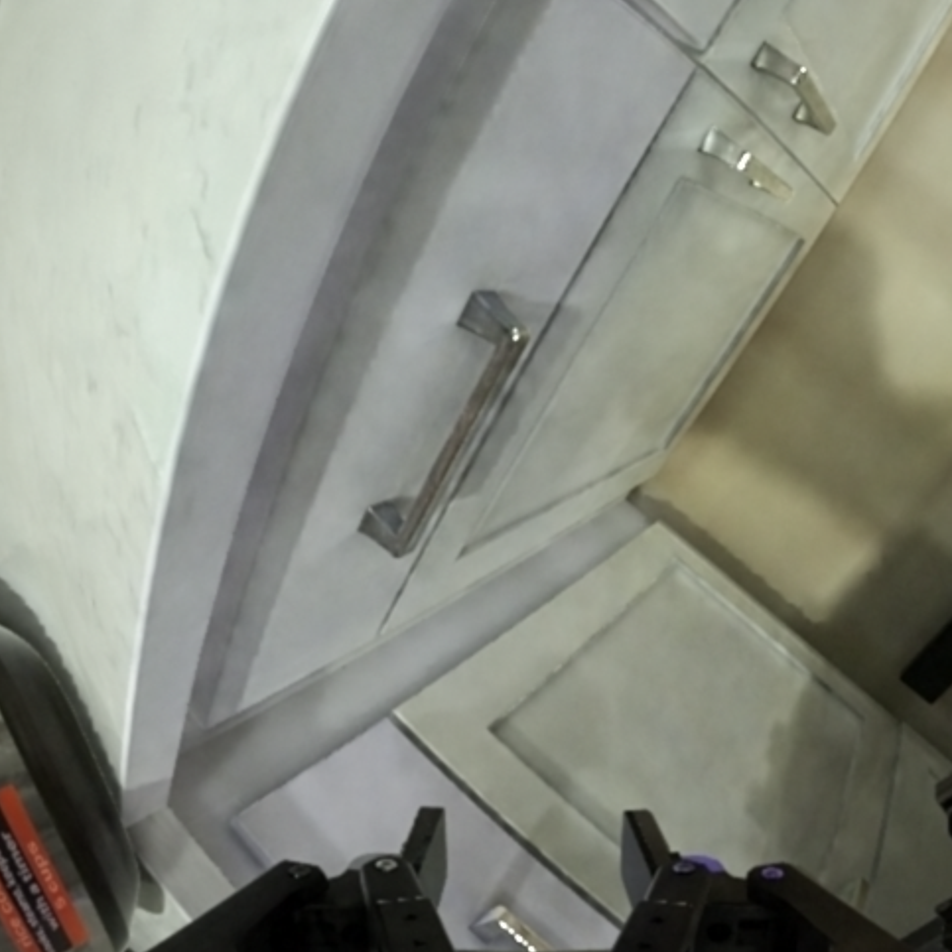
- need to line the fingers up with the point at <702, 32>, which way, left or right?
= right
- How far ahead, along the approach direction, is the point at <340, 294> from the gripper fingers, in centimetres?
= 5.5
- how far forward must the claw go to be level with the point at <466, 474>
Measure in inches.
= 10.2
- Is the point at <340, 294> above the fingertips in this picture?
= Yep.
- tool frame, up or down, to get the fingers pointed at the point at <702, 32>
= up
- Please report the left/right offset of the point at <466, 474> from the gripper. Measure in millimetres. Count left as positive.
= 45
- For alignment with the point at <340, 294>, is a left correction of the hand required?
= Yep.
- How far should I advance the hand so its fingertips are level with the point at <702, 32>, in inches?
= 3.5
